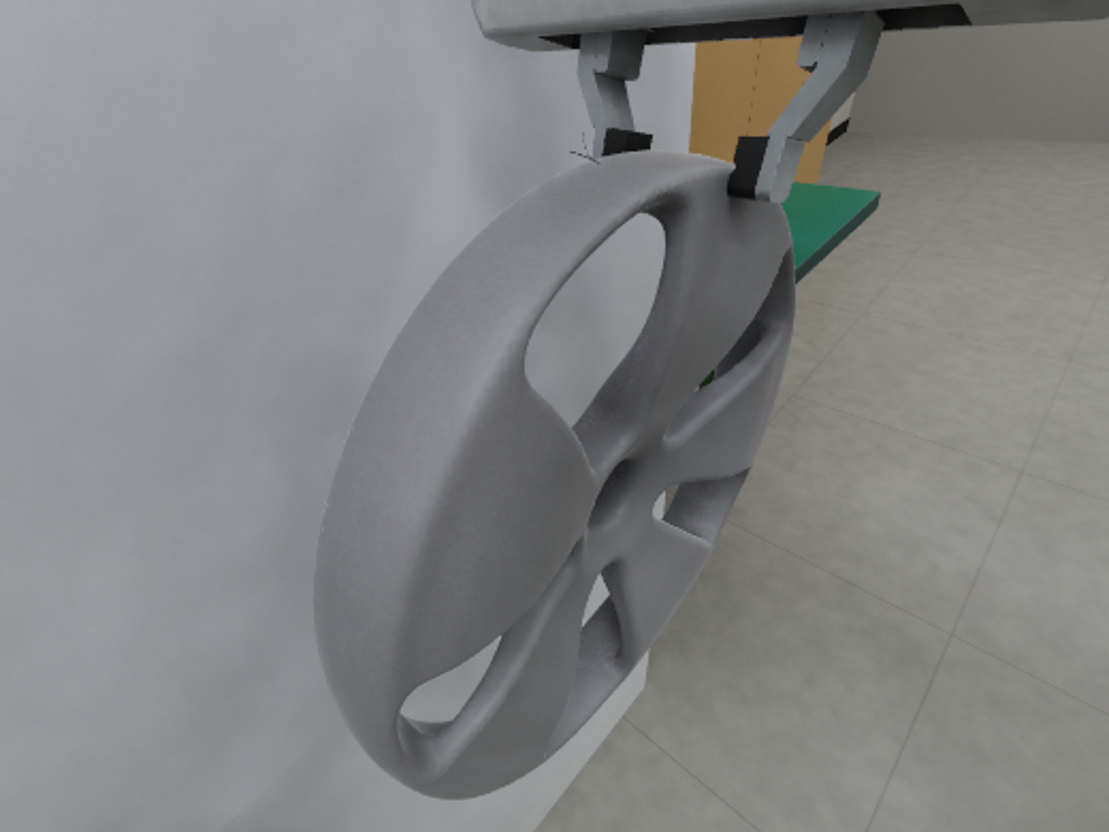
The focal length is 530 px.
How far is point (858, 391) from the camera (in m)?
1.737
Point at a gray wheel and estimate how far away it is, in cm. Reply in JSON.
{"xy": [436, 444], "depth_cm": 13.0}
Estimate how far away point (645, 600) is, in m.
0.298
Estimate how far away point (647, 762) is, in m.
1.064
